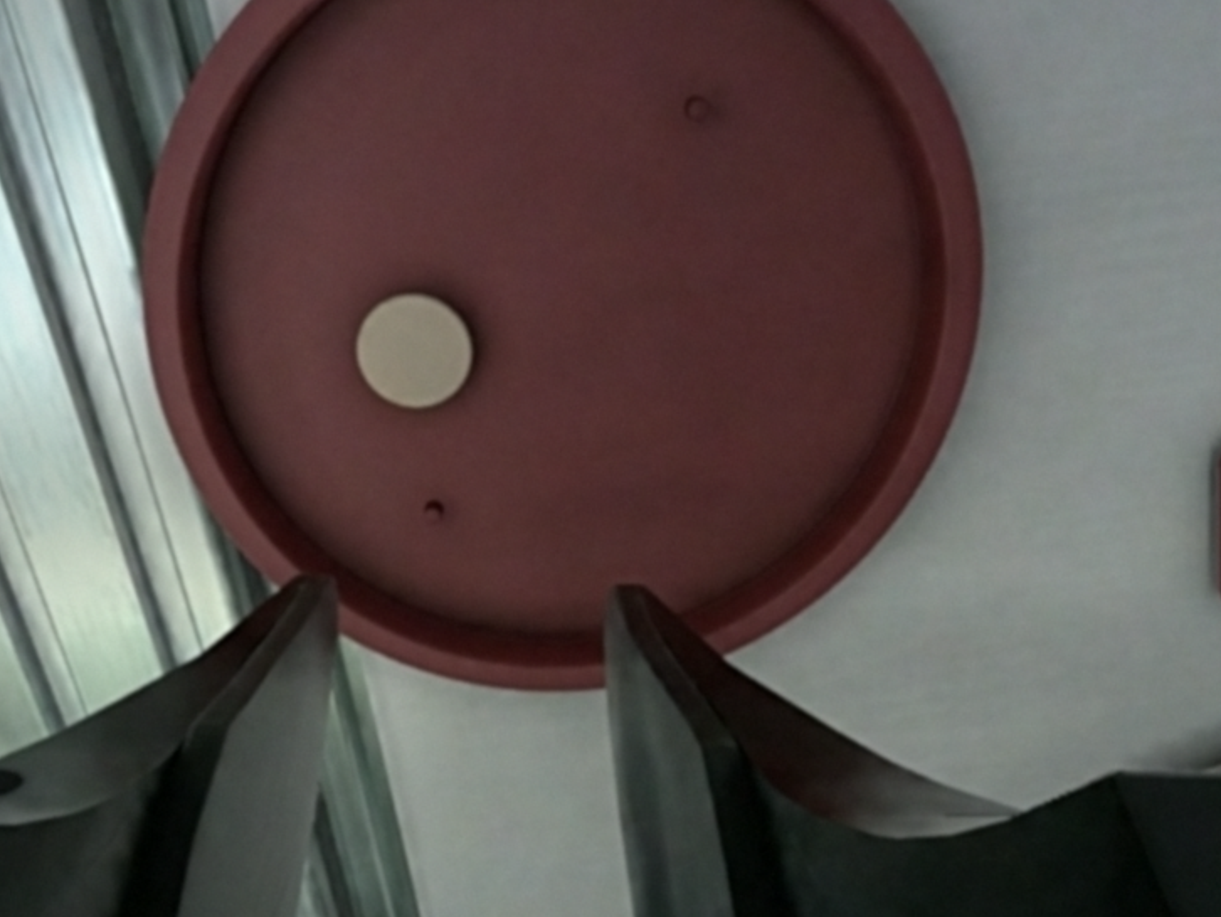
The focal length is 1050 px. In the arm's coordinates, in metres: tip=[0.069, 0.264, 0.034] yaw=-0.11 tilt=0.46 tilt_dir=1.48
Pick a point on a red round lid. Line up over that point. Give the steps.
Red round lid: pixel (502, 256)
Spot straight below the gripper: (477, 407)
Offset right in the picture ≈ 0.005 m
Offset up in the picture ≈ 0.029 m
Picture right, in the arm's axes = (cos(yaw), sin(yaw)) = (cos(-0.11), sin(-0.11)) = (0.994, -0.110)
Picture up, in the arm's axes = (-sin(yaw), cos(yaw)) = (0.110, 0.994)
Move = offset right × picture right + offset up × picture up = 0.005 × (0.994, -0.110) + 0.029 × (0.110, 0.994) = (0.008, 0.028) m
Target = tip + move = (0.069, 0.264) + (0.008, 0.028) = (0.077, 0.292) m
Distance to move = √(0.008² + 0.028²) = 0.029 m
Already lined up (within 0.02 m)? 0.029 ≥ 0.02, so no
